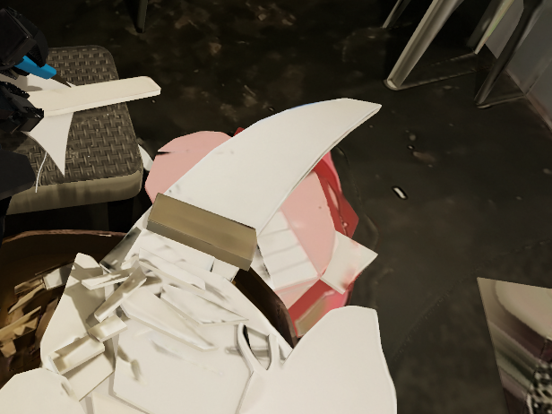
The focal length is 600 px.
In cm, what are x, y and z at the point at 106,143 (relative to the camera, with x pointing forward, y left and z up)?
(97.4, 28.3, 10.5)

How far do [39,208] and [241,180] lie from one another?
0.335 m

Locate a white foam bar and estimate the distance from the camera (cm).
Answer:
(58, 104), 96.6 cm

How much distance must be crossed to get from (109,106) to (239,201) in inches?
11.30

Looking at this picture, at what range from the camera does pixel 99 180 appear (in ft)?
3.092

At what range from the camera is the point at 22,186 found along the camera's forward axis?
0.399m

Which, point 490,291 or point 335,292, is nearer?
point 335,292

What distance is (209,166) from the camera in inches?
39.30

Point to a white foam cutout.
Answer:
(349, 369)

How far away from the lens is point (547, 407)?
4.779ft

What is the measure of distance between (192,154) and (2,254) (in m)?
0.659

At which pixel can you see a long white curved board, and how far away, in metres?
[261, 154], 1.039 metres

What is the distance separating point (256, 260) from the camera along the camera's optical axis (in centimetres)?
134.0

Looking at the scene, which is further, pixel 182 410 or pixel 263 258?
pixel 263 258

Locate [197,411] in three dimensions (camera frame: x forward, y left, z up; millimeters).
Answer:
(757, 98, -254)

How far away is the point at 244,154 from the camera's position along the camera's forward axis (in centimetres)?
103.0

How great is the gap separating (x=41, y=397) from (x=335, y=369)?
37.7 cm

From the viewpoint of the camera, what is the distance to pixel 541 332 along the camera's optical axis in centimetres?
156.0

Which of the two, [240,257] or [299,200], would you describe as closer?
[240,257]

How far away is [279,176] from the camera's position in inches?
40.20
